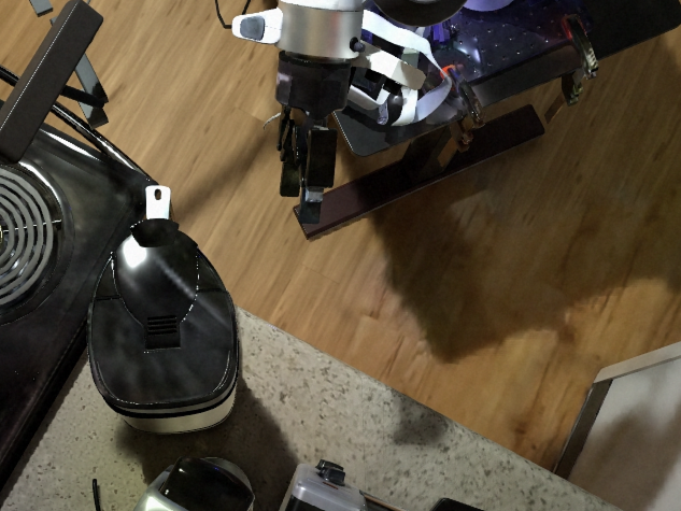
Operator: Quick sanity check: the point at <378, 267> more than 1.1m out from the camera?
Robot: Yes
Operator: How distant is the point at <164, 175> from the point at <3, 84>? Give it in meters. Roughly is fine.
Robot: 0.4m
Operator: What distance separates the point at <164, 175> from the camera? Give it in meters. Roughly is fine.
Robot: 2.3m
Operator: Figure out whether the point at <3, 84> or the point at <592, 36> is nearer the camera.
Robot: The point at <592, 36>
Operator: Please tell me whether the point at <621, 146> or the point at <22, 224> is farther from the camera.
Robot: The point at <621, 146>
